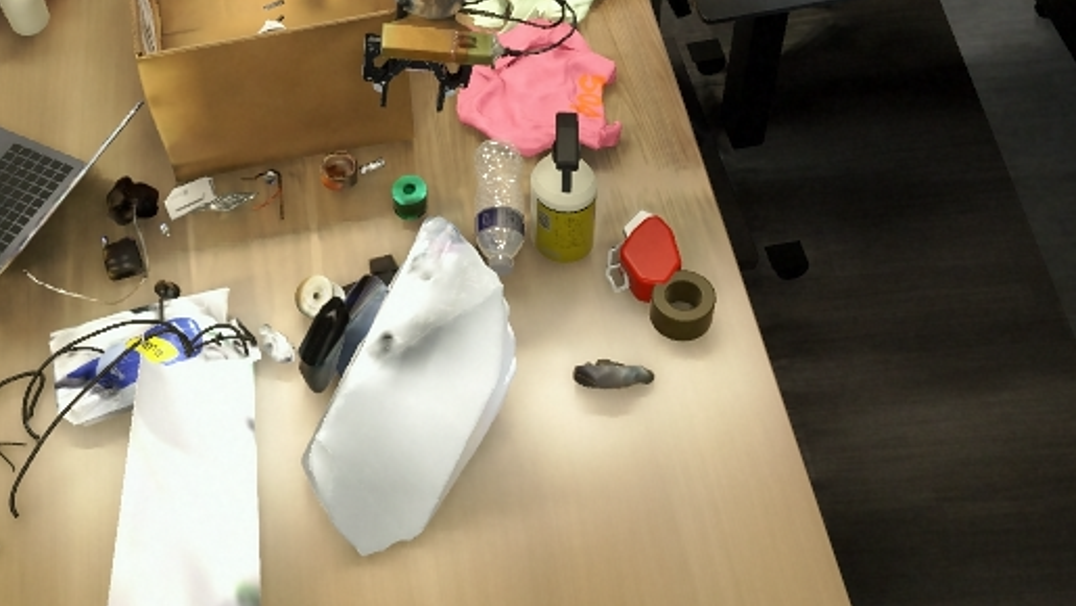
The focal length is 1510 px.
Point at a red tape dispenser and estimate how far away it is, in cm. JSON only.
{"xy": [648, 251], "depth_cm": 195.9}
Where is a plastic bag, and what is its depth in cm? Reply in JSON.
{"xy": [452, 389], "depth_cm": 175.3}
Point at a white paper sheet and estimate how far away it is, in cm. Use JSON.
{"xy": [166, 575], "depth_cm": 171.0}
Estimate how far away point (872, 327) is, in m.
2.698
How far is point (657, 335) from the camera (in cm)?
194.1
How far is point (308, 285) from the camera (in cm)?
199.6
